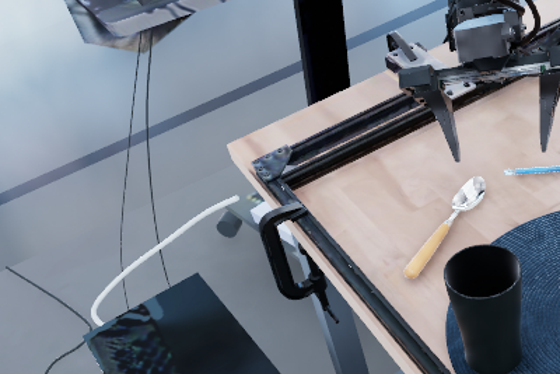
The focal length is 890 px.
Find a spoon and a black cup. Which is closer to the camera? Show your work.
Spoon: at (476, 187), depth ~ 116.9 cm
Black cup: at (483, 321), depth ~ 87.1 cm
Comparison: 87.1 < 116.9
Closer: black cup
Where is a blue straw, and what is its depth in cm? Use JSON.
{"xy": [520, 170], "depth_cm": 118.1}
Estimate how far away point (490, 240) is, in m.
1.101
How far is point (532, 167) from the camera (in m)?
1.191
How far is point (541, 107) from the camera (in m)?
0.853
